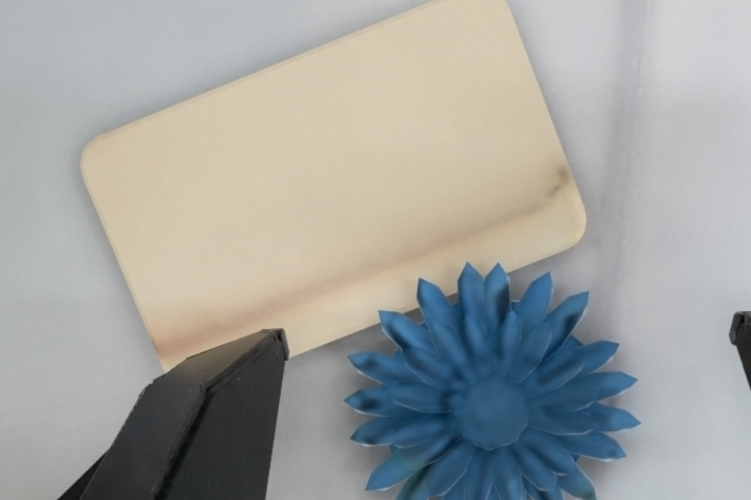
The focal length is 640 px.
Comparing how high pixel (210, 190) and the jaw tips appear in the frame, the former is higher.
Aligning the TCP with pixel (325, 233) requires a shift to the left.
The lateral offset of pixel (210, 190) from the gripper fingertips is 0.06 metres left.
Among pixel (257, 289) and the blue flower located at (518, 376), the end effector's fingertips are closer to the blue flower located at (518, 376).
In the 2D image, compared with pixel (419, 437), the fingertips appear higher.
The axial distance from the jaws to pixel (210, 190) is 0.03 metres.
